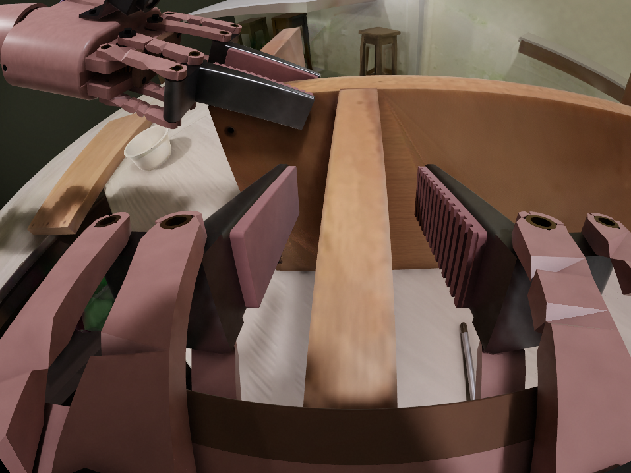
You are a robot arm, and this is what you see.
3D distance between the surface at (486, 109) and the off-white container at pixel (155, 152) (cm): 46.4
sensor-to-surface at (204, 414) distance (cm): 2.1
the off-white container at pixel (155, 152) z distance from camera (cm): 41.9
